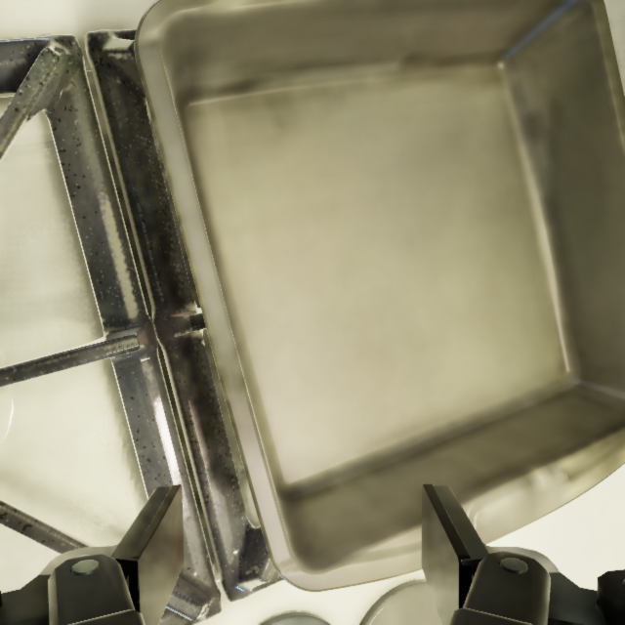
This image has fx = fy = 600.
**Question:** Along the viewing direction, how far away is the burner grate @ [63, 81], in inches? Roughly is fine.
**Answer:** 10 in

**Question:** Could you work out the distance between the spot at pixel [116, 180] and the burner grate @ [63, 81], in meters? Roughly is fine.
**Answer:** 0.05 m

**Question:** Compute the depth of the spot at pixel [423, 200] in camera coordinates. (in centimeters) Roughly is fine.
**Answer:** 29 cm

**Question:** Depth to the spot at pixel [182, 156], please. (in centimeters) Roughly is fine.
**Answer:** 20 cm

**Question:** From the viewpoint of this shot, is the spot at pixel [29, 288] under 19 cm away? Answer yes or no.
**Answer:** no

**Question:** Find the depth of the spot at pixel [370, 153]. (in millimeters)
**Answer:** 283 mm

